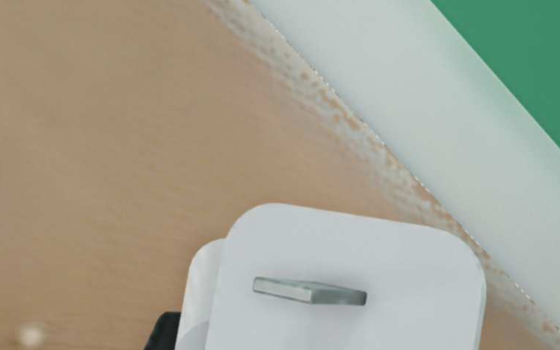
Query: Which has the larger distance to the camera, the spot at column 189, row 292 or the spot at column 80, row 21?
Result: the spot at column 80, row 21
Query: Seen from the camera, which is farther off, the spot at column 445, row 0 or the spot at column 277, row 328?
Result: the spot at column 445, row 0
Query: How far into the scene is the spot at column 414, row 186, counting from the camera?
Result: 16.4 cm
